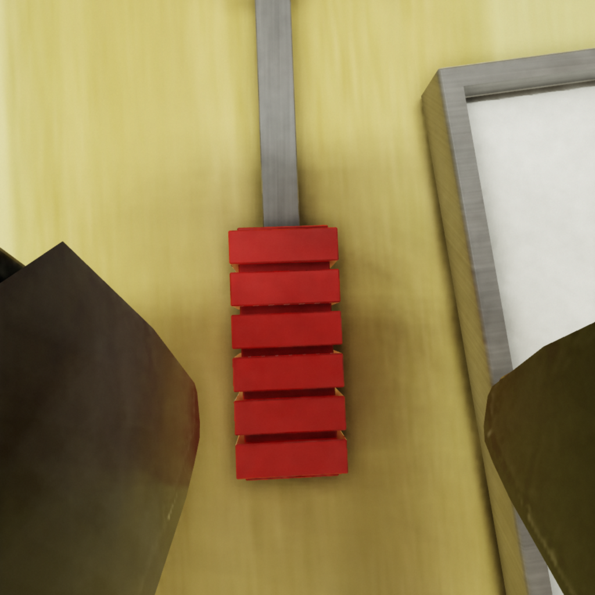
Distance of the spot at 561,548 from the lens?
Options: 1.4 centimeters | 2.3 centimeters | 6.6 centimeters | 3.9 centimeters
-> 6.6 centimeters
Estimate the distance from the camera to the spot at 166,419.
Options: 4.8 centimeters | 10.5 centimeters | 7.1 centimeters
-> 7.1 centimeters
does the camera sit more than 18 centimeters from the spot at 560,289
Options: No | Yes
-> No
What's the depth of the spot at 502,508 in this frame?
Options: 13.5 centimeters | 9.1 centimeters
-> 13.5 centimeters
Distance of the spot at 149,4 from the lens?
Options: 1.8 centimeters | 14.8 centimeters | 7.4 centimeters | 3.7 centimeters
-> 14.8 centimeters
How far are the spot at 149,4 and the spot at 502,508 from each other?
Options: 7.7 centimeters | 16.8 centimeters
-> 16.8 centimeters
